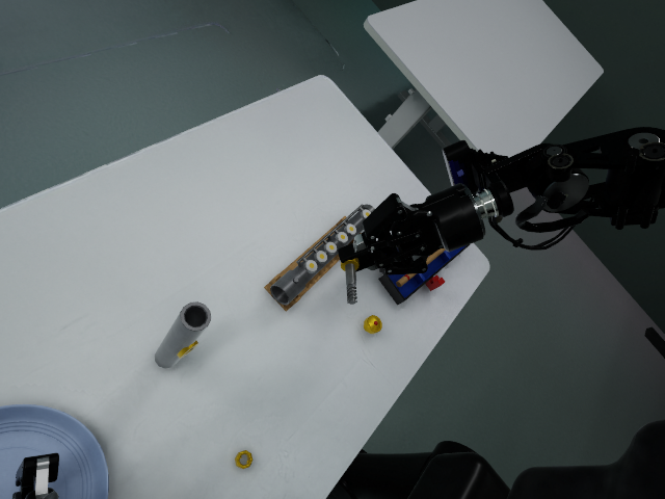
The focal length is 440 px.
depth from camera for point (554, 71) 1671 millimeters
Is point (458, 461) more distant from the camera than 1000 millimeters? nope
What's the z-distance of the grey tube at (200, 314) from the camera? 488 millimeters
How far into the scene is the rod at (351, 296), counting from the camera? 529 millimeters
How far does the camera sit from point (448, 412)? 1750 millimeters
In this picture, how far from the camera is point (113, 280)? 621 millimeters
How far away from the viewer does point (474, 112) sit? 1270 millimeters
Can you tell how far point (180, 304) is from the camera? 650 millimeters
